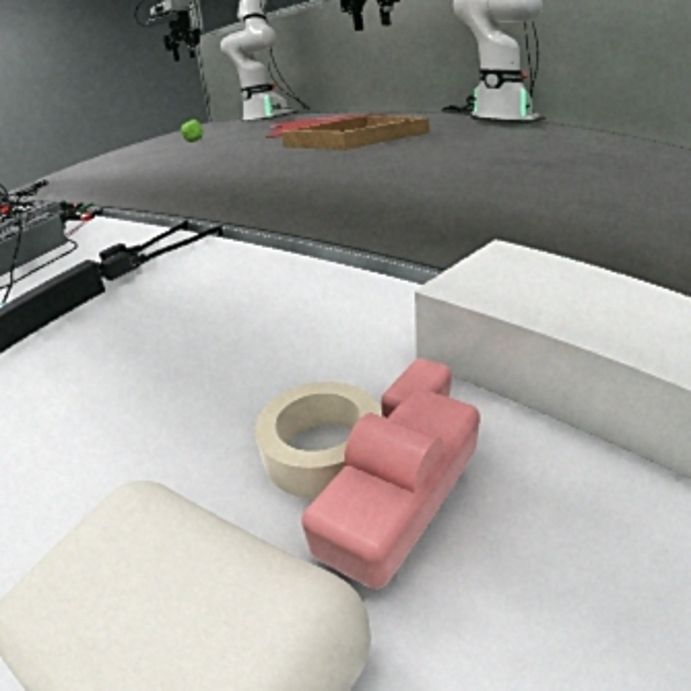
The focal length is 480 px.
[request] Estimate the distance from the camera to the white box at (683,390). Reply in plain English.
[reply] 180 millimeters from the camera.
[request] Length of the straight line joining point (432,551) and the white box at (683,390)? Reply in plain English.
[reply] Somewhere around 136 millimeters.
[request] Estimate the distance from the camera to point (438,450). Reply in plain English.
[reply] 186 millimeters.
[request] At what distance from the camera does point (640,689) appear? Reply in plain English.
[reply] Around 117 millimeters.
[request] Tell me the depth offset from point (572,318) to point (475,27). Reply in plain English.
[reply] Looks like 843 millimeters.
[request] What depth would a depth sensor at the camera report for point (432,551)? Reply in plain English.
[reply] It's roughly 184 millimeters from the lens.
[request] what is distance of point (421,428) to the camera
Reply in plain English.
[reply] The depth is 206 millimeters.
